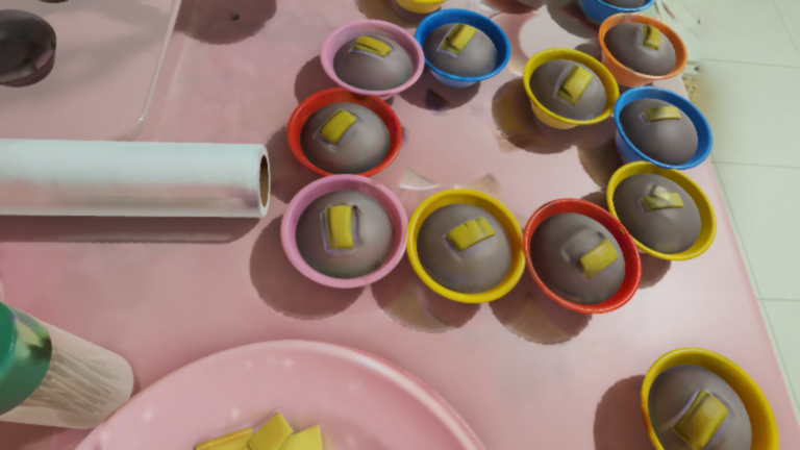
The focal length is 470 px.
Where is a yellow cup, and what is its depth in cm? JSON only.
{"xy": [666, 204], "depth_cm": 31.1}
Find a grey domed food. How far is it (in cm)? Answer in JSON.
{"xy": [454, 257], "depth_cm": 28.4}
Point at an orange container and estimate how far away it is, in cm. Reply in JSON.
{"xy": [639, 45], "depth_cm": 38.3}
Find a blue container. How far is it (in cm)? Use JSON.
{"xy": [671, 120], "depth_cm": 34.8}
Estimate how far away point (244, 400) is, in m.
0.252
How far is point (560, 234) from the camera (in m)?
0.297
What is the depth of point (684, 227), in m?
0.312
